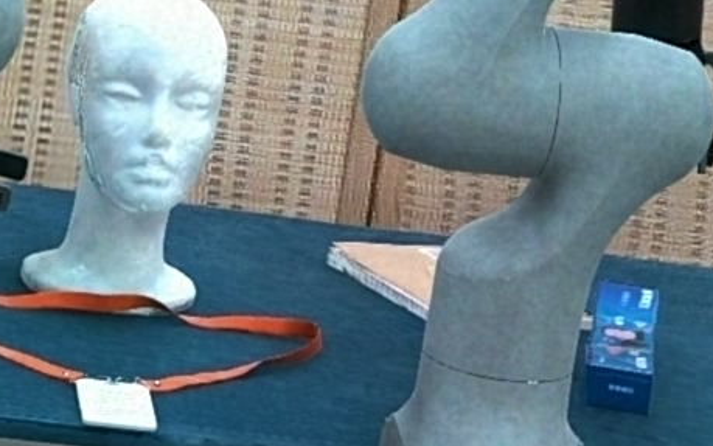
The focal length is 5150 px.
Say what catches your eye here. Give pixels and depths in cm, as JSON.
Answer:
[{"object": "blue box", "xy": [631, 367], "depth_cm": 420.9}, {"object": "orange lanyard", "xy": [70, 299], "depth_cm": 425.1}, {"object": "white badge", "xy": [125, 409], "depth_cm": 398.8}]

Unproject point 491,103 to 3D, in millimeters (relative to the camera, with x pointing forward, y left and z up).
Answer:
(3616, -95, 84)

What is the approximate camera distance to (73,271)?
168.89 inches

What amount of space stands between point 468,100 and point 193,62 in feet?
2.060

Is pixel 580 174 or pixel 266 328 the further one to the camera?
pixel 266 328

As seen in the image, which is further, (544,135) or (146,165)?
(146,165)

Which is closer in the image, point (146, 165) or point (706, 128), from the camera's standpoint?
point (706, 128)

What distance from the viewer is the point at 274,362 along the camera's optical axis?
4182 millimetres

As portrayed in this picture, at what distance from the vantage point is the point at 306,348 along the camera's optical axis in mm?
4206

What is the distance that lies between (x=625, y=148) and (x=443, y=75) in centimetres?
14.2

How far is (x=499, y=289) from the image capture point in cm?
366.0

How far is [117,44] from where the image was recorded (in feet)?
13.793

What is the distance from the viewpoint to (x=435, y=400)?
12.112ft

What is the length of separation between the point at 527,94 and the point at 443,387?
0.227m

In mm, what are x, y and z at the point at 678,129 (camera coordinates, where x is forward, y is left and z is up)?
(3653, -228, 66)

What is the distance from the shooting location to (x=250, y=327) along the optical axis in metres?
4.270

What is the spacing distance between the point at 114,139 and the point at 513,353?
24.81 inches

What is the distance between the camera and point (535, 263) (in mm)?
3656
